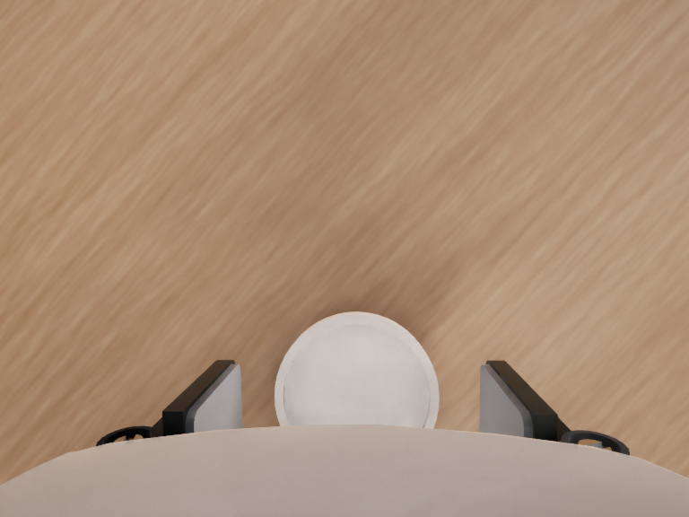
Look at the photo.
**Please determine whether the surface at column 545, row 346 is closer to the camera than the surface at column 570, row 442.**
no

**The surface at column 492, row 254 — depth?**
0.20 m

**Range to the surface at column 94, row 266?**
0.20 m

